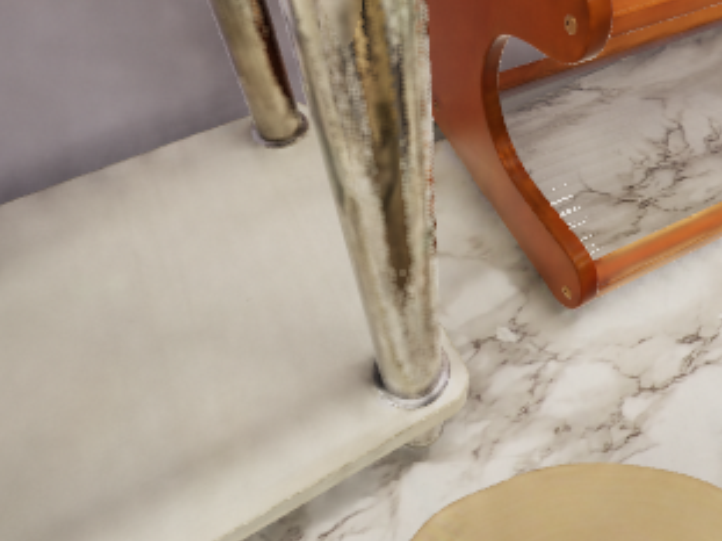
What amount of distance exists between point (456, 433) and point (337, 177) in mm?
201

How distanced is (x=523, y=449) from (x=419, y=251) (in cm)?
17.5

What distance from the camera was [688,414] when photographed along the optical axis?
0.889 feet

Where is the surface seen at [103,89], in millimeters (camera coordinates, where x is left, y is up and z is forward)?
(129, 96, 306)

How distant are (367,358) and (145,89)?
0.193 meters

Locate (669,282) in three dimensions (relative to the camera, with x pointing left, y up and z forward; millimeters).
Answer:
(-181, -6, 307)

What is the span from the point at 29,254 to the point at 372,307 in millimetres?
203

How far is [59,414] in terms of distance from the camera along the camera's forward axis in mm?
251

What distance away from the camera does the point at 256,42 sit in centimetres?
25.7

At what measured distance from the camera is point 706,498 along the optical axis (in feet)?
0.371

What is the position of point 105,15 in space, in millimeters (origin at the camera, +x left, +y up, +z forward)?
(117, 123, 276)

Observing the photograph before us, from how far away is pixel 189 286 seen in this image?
0.896 feet

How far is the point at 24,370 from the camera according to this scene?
26.3cm

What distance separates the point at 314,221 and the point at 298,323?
0.054m

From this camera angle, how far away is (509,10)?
237mm

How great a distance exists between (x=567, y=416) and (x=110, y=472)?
0.651 feet

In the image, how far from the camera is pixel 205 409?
9.52 inches

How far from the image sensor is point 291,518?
0.919 ft
